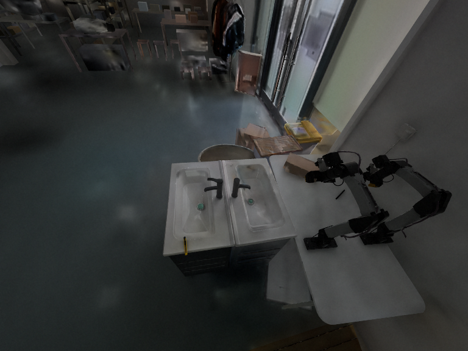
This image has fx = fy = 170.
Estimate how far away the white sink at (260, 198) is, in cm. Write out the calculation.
Actual size ~ 40.5 cm
Edge pixels: (228, 203), (281, 195)
Size in the image = sqrt((281 - 228)**2 + (203 - 195)**2) = 54 px
Depth = focal length * actual size / size in the image = 170 * 40.5 / 54 = 127.5 cm
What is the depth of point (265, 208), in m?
1.303
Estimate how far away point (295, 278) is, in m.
1.595
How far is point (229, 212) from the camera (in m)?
1.127
